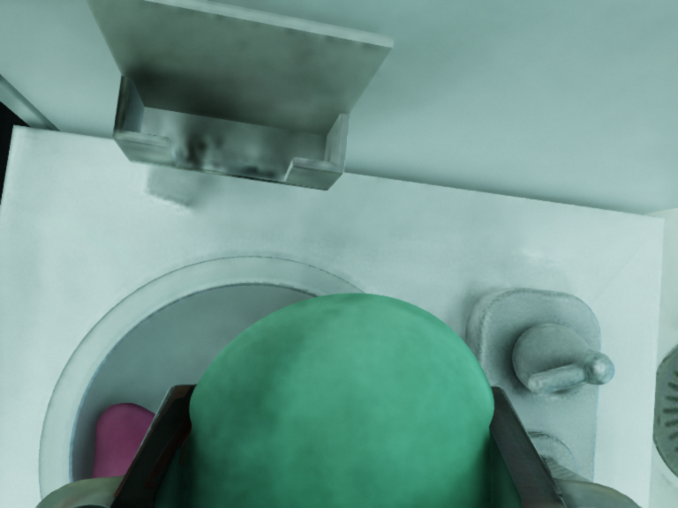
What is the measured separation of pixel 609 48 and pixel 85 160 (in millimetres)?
199

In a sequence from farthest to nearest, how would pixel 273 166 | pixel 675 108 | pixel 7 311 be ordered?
pixel 7 311 → pixel 273 166 → pixel 675 108

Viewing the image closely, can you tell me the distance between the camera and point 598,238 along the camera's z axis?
28.2 cm

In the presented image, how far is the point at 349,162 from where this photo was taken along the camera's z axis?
25.9 cm

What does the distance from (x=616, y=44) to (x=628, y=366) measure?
19.7 centimetres

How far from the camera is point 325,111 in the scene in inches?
6.56

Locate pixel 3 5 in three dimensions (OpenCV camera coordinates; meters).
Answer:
(-0.080, -0.059, 0.140)

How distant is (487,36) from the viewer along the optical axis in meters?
0.13

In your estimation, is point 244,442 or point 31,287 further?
point 31,287

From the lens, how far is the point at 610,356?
0.913ft

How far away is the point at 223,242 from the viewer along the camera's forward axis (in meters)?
0.25

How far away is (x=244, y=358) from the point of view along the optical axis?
10.1 cm

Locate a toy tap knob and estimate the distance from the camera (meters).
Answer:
[556, 370], 0.215 meters

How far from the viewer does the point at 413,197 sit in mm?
267

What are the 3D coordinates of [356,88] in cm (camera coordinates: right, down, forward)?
(0.4, -4.1, 14.7)

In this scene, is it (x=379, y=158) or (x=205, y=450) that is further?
(x=379, y=158)

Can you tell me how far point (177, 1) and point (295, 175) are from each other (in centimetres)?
6.6

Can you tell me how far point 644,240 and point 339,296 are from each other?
229 mm
